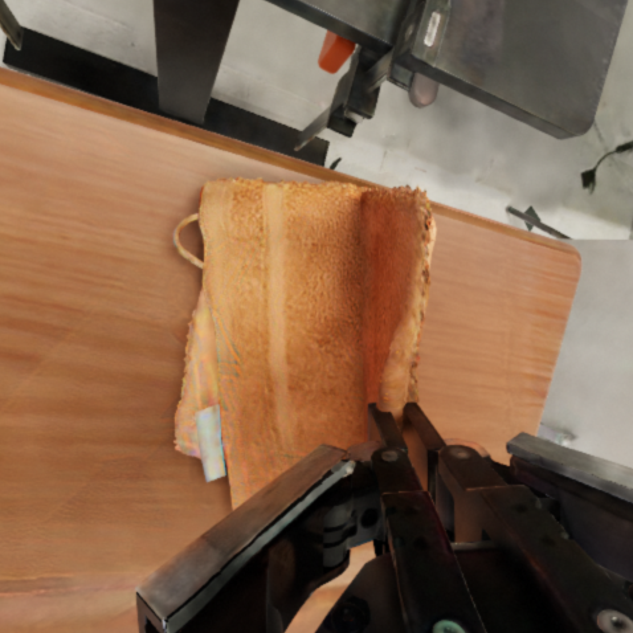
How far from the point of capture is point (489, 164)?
3.670ft

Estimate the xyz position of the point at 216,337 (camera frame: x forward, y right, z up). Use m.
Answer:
(0.212, -0.050, -0.010)

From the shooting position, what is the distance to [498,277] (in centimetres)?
27.5

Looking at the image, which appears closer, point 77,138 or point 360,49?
point 77,138

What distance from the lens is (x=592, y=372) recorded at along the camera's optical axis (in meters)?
0.447

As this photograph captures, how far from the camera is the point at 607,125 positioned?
1.225 metres

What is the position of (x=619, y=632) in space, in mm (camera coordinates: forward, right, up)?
(61, 43, -45)

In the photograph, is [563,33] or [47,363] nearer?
[47,363]

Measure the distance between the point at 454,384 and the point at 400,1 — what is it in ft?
0.807

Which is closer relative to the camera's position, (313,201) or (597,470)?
(597,470)

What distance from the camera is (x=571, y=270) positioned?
0.968 feet

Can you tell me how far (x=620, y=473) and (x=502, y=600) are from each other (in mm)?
48

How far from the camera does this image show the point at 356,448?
13.4 centimetres

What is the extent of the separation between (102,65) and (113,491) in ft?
2.680

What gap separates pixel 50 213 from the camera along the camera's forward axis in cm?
18.7

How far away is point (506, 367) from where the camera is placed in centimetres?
29.1

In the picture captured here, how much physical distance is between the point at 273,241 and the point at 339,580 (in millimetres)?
220
